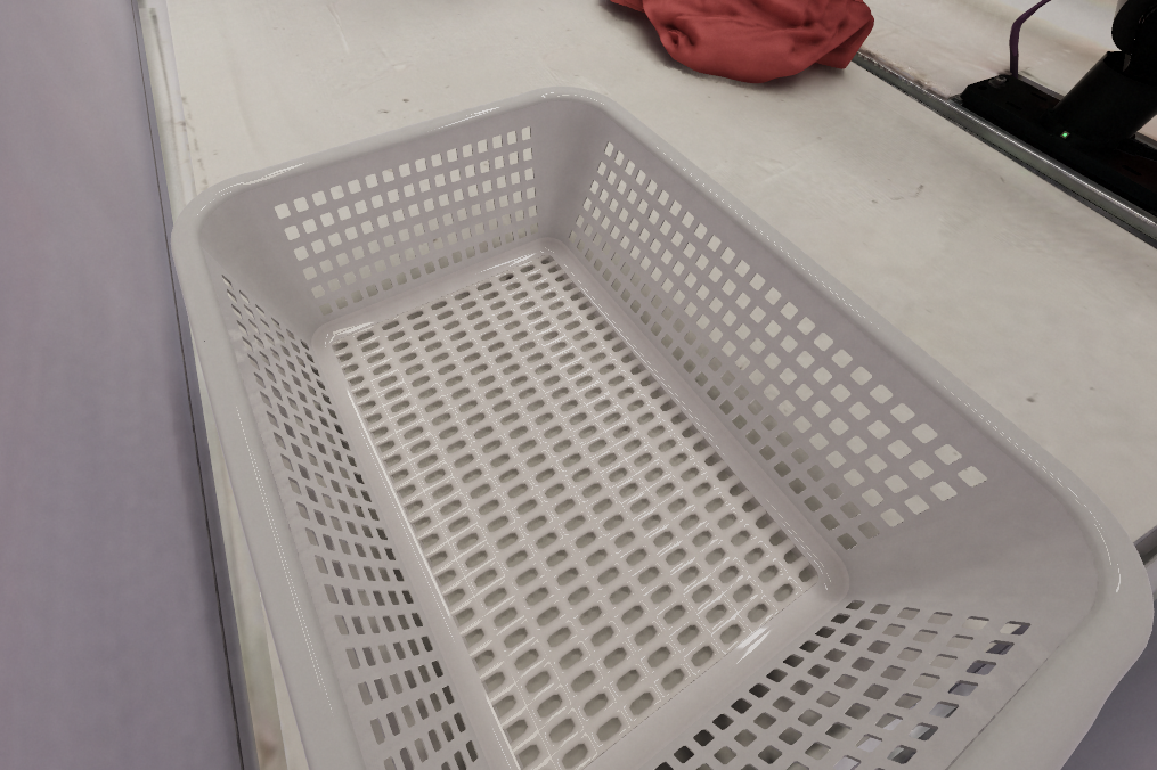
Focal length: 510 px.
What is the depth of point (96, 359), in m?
0.23
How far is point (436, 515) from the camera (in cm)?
27.2
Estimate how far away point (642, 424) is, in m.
0.31
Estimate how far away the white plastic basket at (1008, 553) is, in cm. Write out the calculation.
Real size ≈ 27.2 cm
Edges: (267, 618), (1004, 415)
Size in pixels = sqrt((1004 - 267)^2 + (618 - 415)^2) = 764 px
Distance from the camera = focal length * real size / size in pixels = 510 * 27.2 / 764 = 18.2 cm
